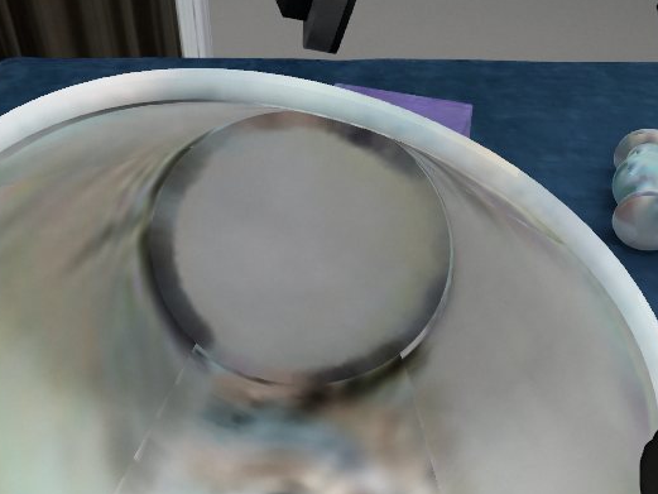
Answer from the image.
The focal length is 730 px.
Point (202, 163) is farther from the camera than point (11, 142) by 7.5 cm.
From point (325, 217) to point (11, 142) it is 8.1 cm.
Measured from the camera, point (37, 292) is 9.8 cm away.
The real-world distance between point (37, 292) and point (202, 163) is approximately 4.6 cm.
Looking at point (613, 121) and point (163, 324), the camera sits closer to point (163, 324).
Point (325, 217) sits 13.7 cm from the camera.
